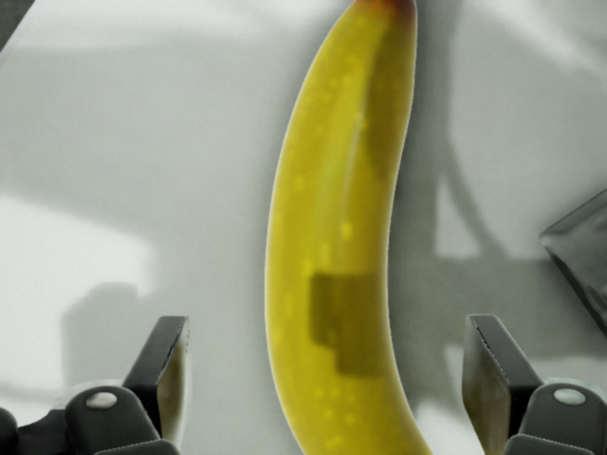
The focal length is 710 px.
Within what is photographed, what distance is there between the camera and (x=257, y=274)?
0.236m

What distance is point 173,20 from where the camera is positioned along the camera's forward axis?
215 mm

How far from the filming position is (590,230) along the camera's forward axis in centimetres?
21.5

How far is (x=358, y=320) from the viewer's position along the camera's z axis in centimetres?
20.3

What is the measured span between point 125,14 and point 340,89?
71mm

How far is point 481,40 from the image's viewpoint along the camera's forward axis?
0.216 meters

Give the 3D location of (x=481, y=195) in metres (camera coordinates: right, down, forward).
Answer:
(0.057, -0.010, 0.229)

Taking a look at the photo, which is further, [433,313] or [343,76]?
[433,313]

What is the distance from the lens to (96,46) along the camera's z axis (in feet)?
0.711

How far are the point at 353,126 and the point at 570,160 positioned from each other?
79 millimetres

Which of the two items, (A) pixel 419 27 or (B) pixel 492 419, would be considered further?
(A) pixel 419 27

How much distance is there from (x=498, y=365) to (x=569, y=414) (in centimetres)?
2.4

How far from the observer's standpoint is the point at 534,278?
23.6cm

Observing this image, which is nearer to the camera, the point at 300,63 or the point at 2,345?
the point at 300,63

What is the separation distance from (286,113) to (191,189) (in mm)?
39

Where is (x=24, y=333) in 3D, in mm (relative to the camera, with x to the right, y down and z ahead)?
(-94, 36, 241)

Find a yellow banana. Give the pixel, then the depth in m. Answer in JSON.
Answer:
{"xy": [329, 179], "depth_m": 0.196}

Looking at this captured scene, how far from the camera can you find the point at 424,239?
0.233 meters
